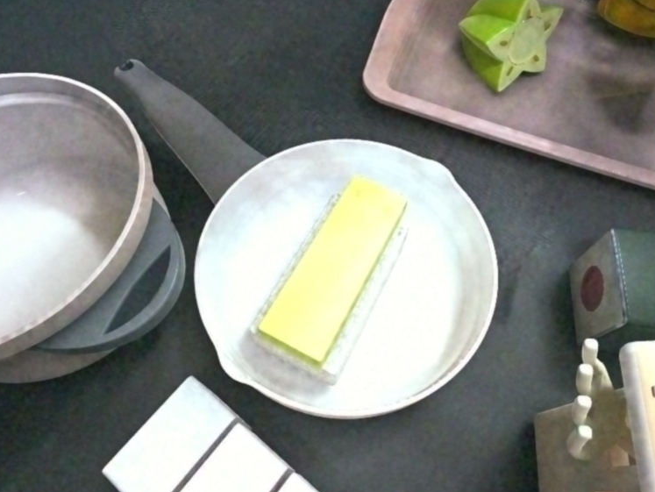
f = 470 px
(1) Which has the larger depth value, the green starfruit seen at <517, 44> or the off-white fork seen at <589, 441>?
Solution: The green starfruit.
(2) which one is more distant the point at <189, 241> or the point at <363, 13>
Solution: The point at <363, 13>.
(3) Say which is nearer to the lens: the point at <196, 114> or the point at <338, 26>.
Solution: The point at <196, 114>.
